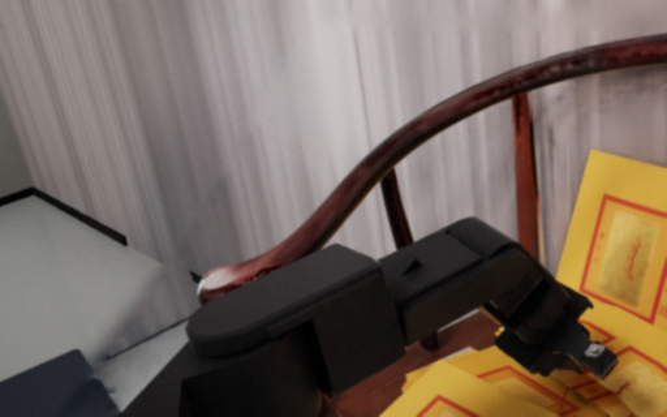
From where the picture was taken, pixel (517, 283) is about 0.7 meters away.
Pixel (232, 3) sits 1.6 meters from the camera.
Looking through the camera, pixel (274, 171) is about 1.7 meters away.
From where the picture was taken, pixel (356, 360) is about 0.6 meters away.
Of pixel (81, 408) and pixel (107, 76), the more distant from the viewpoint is pixel (107, 76).
